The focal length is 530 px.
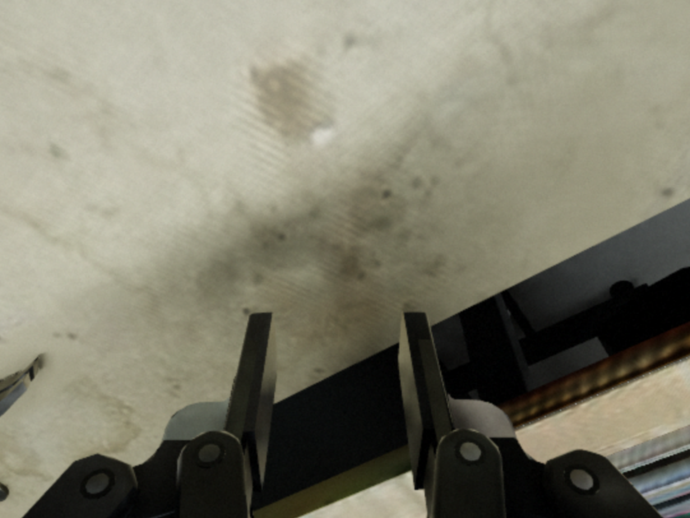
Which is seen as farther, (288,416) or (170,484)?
(288,416)

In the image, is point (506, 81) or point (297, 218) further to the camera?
point (297, 218)

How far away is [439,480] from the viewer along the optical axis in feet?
0.306

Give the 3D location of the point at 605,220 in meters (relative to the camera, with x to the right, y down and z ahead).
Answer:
(0.086, -0.013, 0.175)

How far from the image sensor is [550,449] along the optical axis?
1.394ft

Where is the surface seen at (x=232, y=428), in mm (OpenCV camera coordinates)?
(-22, 33, 104)

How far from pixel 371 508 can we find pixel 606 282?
1.060m

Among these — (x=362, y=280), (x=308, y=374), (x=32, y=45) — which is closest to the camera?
(x=32, y=45)

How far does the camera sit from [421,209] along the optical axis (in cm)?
17.3

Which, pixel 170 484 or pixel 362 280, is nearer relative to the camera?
pixel 170 484

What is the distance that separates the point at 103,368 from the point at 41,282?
44 mm

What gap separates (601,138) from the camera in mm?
160

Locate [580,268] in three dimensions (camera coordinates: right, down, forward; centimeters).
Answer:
(57.4, 2.3, 129.2)

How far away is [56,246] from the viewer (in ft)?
0.595

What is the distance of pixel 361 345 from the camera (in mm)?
206

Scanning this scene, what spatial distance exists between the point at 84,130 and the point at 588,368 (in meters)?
0.388

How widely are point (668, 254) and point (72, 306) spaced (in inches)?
54.26

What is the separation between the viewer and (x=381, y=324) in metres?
0.200

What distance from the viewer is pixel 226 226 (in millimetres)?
177

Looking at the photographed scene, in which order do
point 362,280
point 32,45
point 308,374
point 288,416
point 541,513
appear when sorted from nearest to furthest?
point 541,513
point 32,45
point 362,280
point 308,374
point 288,416

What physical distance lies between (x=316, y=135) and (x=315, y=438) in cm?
161.5

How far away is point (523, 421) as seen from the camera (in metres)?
0.412

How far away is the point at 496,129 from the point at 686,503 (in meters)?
0.382
